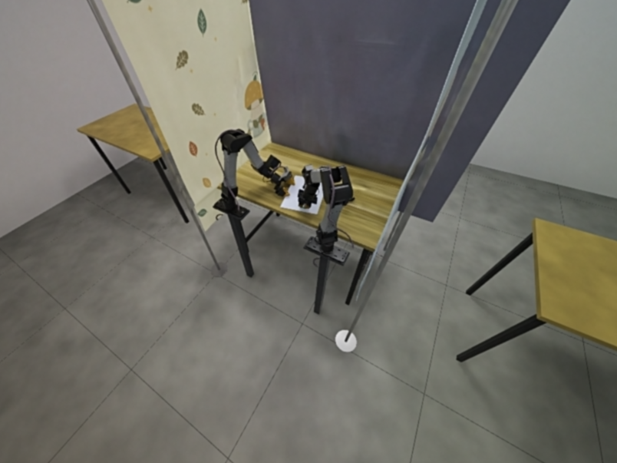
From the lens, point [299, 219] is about 1.31 m away.
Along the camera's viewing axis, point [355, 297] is 1.82 m out.
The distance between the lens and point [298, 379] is 1.45 m.
